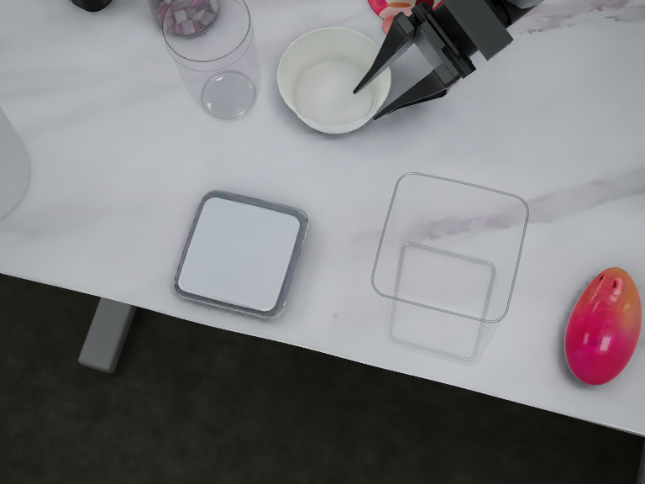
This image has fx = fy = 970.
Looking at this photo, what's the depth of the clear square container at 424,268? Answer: 0.996 metres
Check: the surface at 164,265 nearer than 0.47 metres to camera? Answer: No
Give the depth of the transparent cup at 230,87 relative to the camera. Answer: 0.969 metres
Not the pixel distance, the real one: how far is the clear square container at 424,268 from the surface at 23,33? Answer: 0.531 metres
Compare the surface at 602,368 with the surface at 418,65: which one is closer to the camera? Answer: The surface at 602,368
